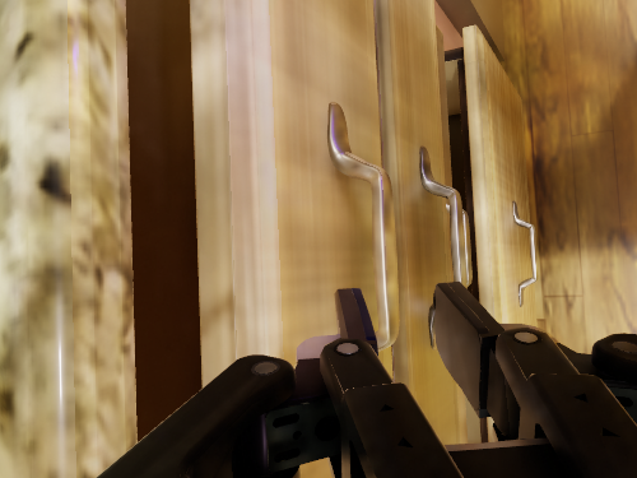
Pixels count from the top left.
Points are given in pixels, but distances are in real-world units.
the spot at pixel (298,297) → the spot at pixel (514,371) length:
10 cm
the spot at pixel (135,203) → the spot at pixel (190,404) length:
27 cm
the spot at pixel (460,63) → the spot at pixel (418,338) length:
39 cm
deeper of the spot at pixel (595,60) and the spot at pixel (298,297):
the spot at pixel (595,60)
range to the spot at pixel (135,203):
35 cm
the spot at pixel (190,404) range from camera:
10 cm
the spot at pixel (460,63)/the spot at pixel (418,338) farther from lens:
the spot at pixel (460,63)
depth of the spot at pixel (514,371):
11 cm
